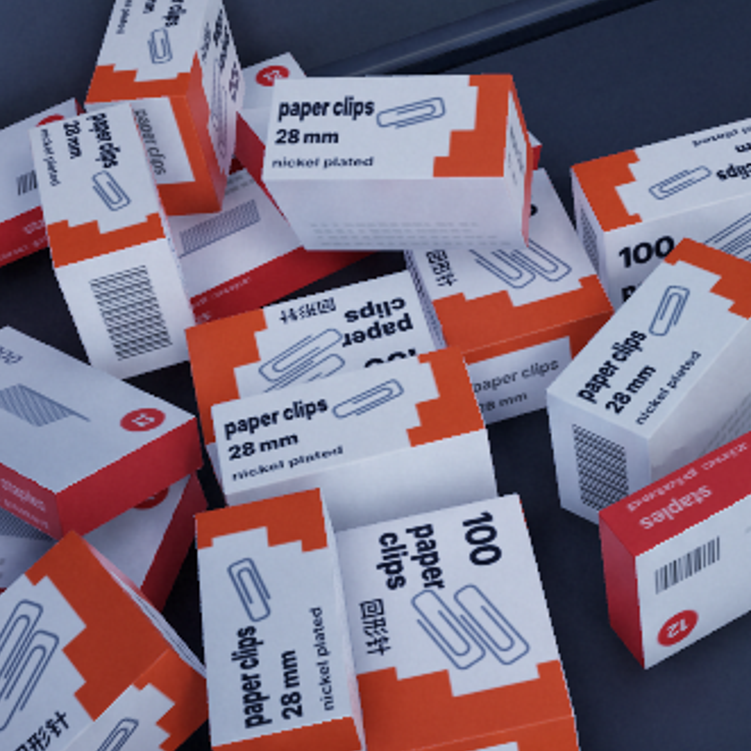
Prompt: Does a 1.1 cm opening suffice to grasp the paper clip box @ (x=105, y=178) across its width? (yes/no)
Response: no

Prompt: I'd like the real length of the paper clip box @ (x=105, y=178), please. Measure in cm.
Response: Based on the photo, the length of the paper clip box @ (x=105, y=178) is estimated at 6.2 cm.

